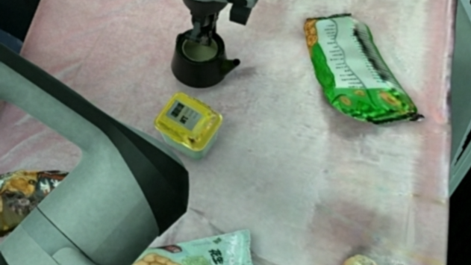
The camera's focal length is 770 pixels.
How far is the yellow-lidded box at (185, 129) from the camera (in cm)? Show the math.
True size ≈ 8.7 cm
Opposite edges: (174, 147), (203, 103)
Size in pixels = sqrt((203 - 174)^2 + (147 - 103)^2) = 53 px
Depth = focal length * true size / size in pixels = 770 * 8.7 / 53 = 126.4 cm
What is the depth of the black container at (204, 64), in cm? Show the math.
True size ≈ 10.5 cm
Opposite edges: (177, 34), (220, 82)
Size in pixels = sqrt((220 - 177)^2 + (82 - 34)^2) = 64 px
Depth = focal length * true size / size in pixels = 770 * 10.5 / 64 = 126.3 cm
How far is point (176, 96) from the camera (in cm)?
119.5
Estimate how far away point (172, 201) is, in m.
0.662
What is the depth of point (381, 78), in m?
1.287
